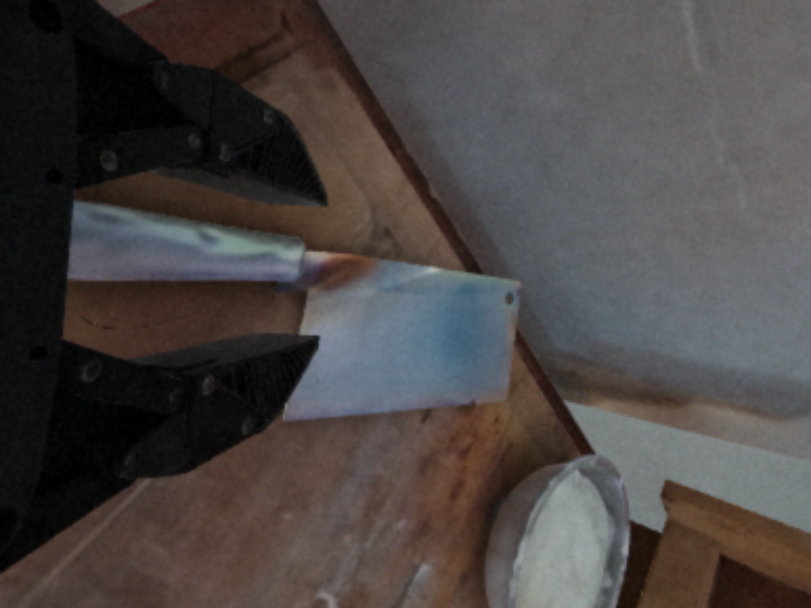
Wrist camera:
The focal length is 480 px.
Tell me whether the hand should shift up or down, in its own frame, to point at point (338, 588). down
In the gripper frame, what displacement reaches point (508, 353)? 7.5cm right, 6.0cm down, 18.4cm forward
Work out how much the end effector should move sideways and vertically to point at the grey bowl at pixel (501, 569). 7.2cm right, 19.0cm down
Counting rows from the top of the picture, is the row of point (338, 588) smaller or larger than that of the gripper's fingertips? larger
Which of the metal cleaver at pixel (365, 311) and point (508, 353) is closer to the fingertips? the metal cleaver
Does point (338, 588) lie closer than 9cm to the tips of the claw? no
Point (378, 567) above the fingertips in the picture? no
